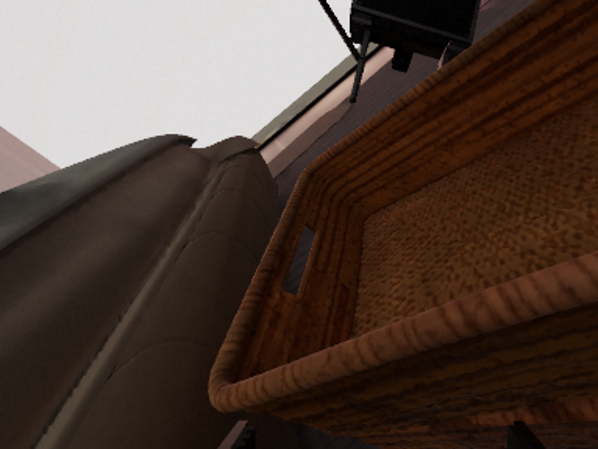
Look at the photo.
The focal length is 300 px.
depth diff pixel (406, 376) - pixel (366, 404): -3 centimetres.
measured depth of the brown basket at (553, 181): 22 centimetres.
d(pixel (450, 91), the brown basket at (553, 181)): 14 centimetres.
